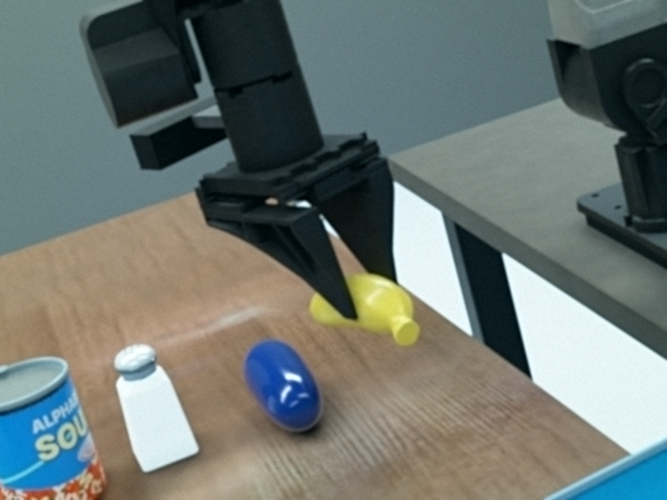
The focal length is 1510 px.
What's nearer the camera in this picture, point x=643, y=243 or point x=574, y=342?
point x=643, y=243
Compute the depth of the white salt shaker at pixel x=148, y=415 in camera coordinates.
approximately 95.5 cm
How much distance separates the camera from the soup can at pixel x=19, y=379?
approximately 95.1 cm
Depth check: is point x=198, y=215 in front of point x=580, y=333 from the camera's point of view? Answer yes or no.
yes
